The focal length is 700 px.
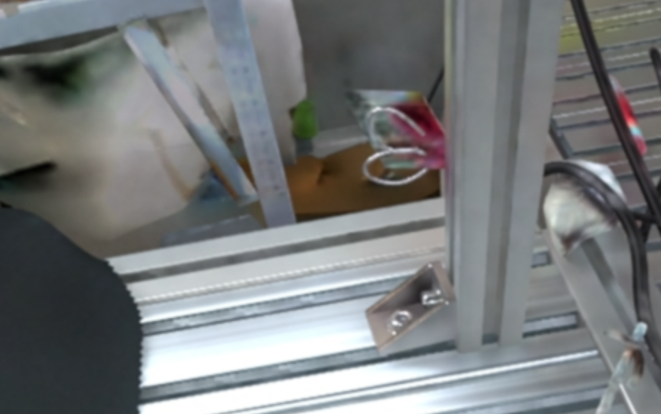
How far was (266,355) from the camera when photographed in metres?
0.343

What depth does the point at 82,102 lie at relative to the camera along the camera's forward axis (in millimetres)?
1131

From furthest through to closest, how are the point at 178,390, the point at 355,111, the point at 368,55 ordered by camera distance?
the point at 368,55, the point at 178,390, the point at 355,111

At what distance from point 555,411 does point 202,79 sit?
93.0 centimetres

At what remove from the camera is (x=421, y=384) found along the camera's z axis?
1.057ft

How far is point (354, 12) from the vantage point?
1.480 meters

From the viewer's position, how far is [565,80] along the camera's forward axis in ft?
1.817

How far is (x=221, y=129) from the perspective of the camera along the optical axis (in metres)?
1.207

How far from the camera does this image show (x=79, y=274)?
0.396m

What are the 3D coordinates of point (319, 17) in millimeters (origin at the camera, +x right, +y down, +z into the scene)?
(-23, -402, 1481)

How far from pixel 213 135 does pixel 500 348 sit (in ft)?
2.761

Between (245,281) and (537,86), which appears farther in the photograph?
(245,281)

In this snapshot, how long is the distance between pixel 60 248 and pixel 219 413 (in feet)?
0.500

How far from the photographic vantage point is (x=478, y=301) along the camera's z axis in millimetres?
302

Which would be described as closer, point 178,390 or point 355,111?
point 355,111

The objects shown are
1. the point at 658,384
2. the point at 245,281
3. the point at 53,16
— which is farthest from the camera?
the point at 53,16

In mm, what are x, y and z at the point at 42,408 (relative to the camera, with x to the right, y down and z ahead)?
(-138, 96, 337)

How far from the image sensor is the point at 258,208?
1.421 meters

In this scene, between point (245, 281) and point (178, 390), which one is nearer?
point (178, 390)

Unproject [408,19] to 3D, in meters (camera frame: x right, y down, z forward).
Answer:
(0.168, -0.405, 1.505)

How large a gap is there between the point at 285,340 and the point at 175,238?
110.1 centimetres

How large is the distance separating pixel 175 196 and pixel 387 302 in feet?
3.316

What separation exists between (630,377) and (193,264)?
234 millimetres
